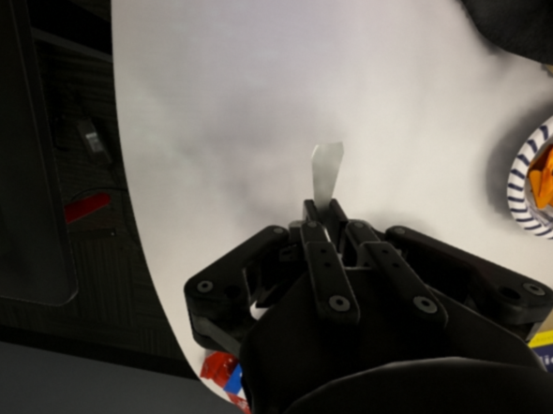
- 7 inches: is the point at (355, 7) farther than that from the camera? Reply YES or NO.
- YES
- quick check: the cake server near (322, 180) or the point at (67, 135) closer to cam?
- the cake server near (322, 180)
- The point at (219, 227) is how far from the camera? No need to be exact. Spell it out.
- twelve inches
